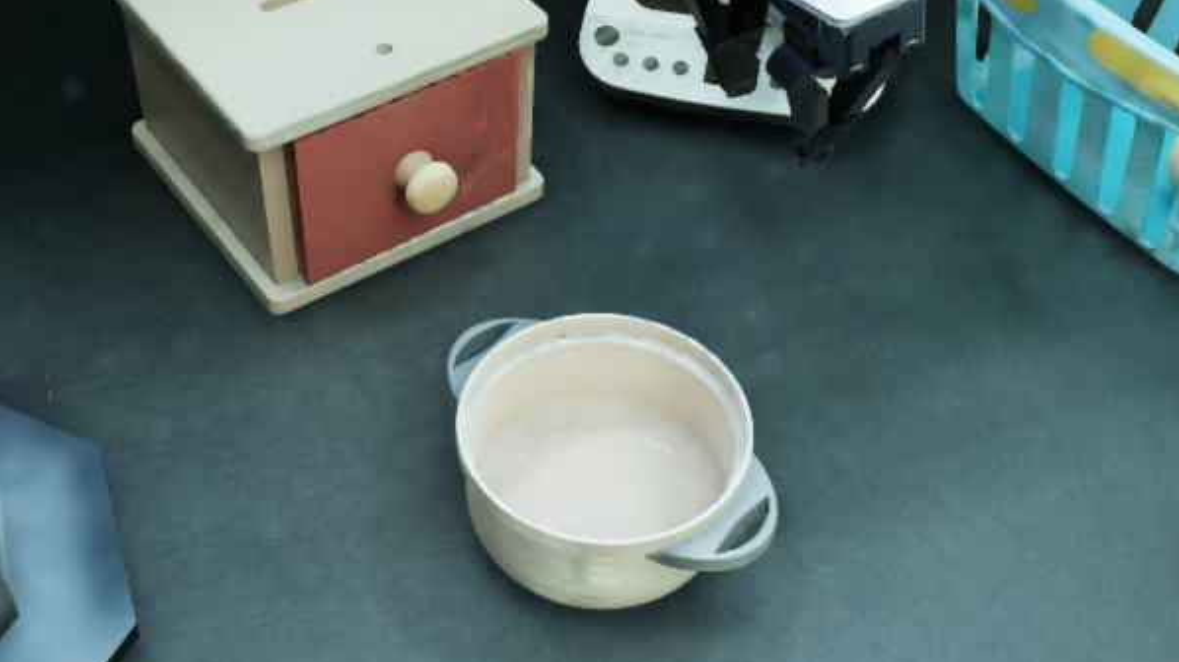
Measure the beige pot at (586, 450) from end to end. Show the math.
Physical span: about 11.4 cm
Edges: (465, 483), (752, 423)
Span in the image = sqrt((752 - 465)^2 + (483 - 423)^2) = 293 px
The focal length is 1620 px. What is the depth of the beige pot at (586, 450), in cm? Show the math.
Depth = focal length * physical span / span in the image = 1620 * 11.4 / 293 = 63.0 cm
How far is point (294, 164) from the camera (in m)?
0.672
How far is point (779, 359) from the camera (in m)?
0.719
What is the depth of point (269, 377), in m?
0.700
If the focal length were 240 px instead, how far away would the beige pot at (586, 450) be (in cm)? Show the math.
Depth = focal length * physical span / span in the image = 240 * 11.4 / 293 = 9.3 cm
